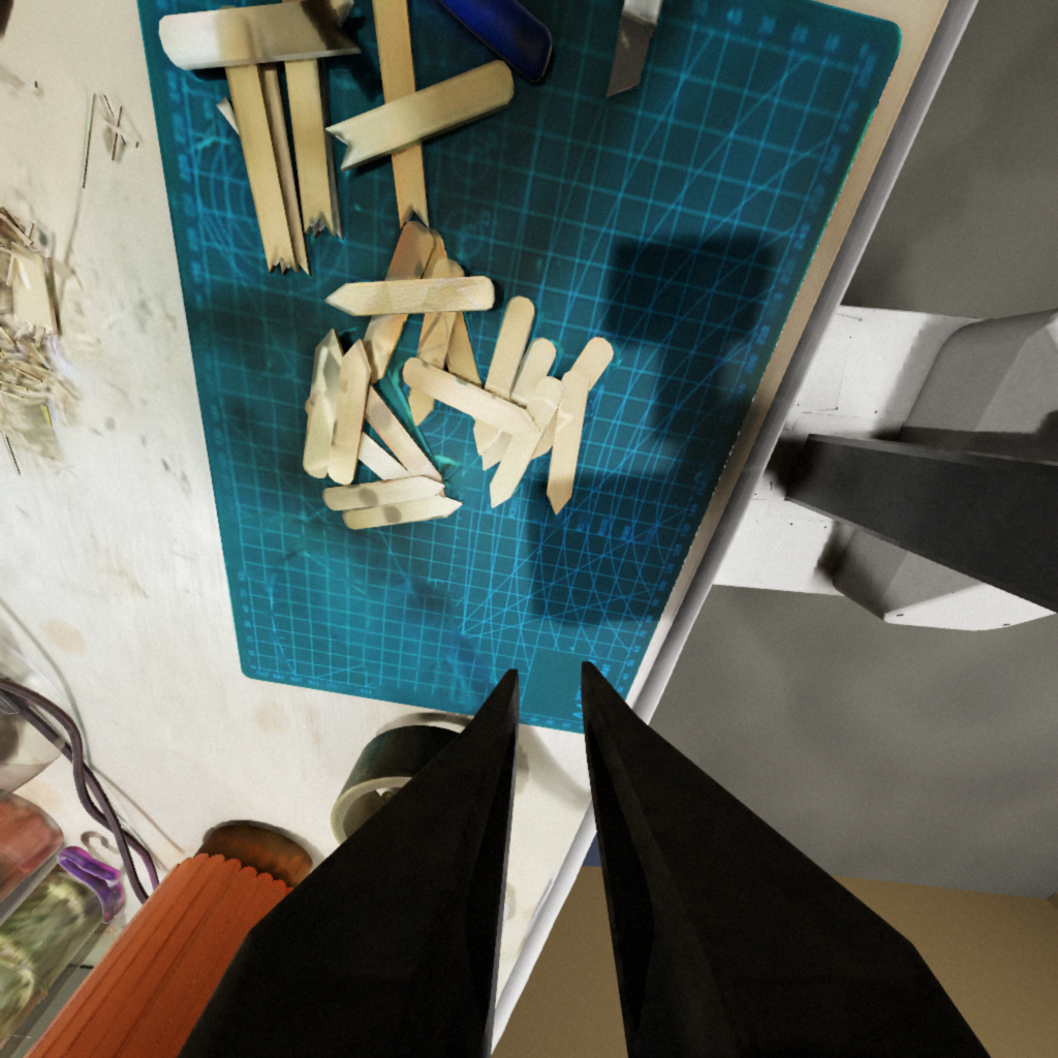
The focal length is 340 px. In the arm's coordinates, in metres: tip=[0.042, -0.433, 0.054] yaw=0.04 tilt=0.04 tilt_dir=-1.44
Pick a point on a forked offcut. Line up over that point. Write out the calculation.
Forked offcut: pixel (391, 134)
Going straight down, the gripper lands at: (546, 575)
Error right in the image: about -0.048 m
Error up in the image: about 0.162 m
Image right, in the arm's axes = (cos(yaw), sin(yaw)) = (cos(0.04), sin(0.04)) = (0.999, 0.040)
Image up, in the arm's axes = (-sin(yaw), cos(yaw)) = (-0.040, 0.999)
Move = error right * image right + error up * image up = -0.048 * (0.999, 0.040) + 0.162 * (-0.040, 0.999) = (-0.054, 0.160) m
Target = tip + move = (0.042, -0.433) + (-0.054, 0.160) = (-0.012, -0.273) m
Distance to move = sqrt((-0.054)^2 + 0.160^2) = 0.169 m
Lined up before the move (within 0.02 m)? 0.169 >= 0.02, so no
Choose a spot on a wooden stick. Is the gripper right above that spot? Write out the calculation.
Wooden stick: pixel (538, 409)
Going straight down, the gripper lands at: (546, 575)
Error right in the image: about -0.002 m
Error up in the image: about 0.079 m
Image right, in the arm's axes = (cos(yaw), sin(yaw)) = (cos(0.04), sin(0.04)) = (0.999, 0.040)
Image up, in the arm's axes = (-sin(yaw), cos(yaw)) = (-0.040, 0.999)
Move = error right * image right + error up * image up = -0.002 * (0.999, 0.040) + 0.079 * (-0.040, 0.999) = (-0.005, 0.079) m
Target = tip + move = (0.042, -0.433) + (-0.005, 0.079) = (0.037, -0.354) m
Distance to move = sqrt((-0.005)^2 + 0.079^2) = 0.079 m
Lined up (within 0.02 m)? 0.079 >= 0.02, so no
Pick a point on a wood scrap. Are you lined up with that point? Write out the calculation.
Wood scrap: pixel (30, 269)
Going straight down, the gripper lands at: (546, 575)
Error right in the image: about -0.194 m
Error up in the image: about 0.135 m
Image right, in the arm's axes = (cos(yaw), sin(yaw)) = (cos(0.04), sin(0.04)) = (0.999, 0.040)
Image up, in the arm's axes = (-sin(yaw), cos(yaw)) = (-0.040, 0.999)
Move = error right * image right + error up * image up = -0.194 * (0.999, 0.040) + 0.135 * (-0.040, 0.999) = (-0.199, 0.127) m
Target = tip + move = (0.042, -0.433) + (-0.199, 0.127) = (-0.157, -0.306) m
Distance to move = sqrt((-0.199)^2 + 0.127^2) = 0.236 m
Lined up (within 0.02 m)? 0.236 >= 0.02, so no
